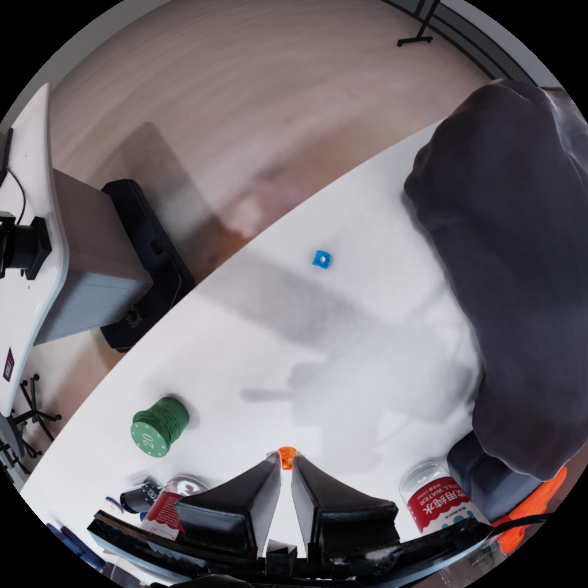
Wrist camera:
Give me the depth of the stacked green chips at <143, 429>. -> 14.5 centimeters
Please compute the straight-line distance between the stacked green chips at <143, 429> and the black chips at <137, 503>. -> 16.9 centimeters
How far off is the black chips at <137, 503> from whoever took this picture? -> 16.1 centimeters
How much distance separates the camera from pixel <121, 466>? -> 20.0 centimeters
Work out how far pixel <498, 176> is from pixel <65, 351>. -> 183.0 centimeters
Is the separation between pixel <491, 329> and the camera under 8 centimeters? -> no
